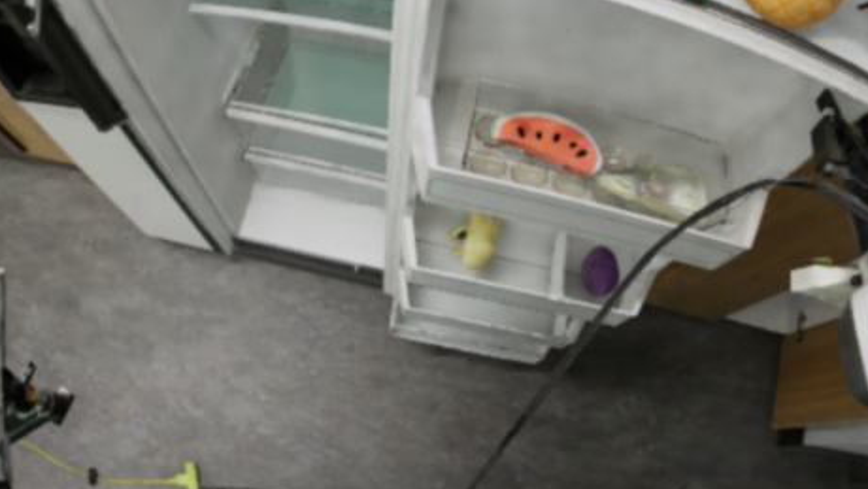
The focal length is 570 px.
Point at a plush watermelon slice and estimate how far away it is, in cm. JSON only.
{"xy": [542, 140], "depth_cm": 62.6}
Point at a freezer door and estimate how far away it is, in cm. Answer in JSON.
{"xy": [31, 12], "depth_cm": 59.4}
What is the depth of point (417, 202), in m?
1.02
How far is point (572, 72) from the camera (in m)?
0.63
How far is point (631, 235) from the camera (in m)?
0.62
